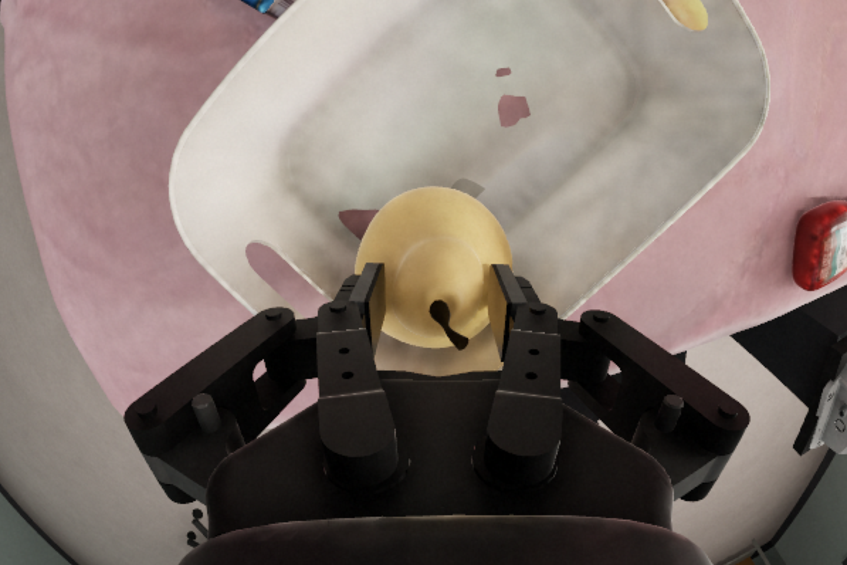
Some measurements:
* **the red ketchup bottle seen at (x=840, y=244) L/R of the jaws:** right
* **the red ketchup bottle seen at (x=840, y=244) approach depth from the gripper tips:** 7.3 cm
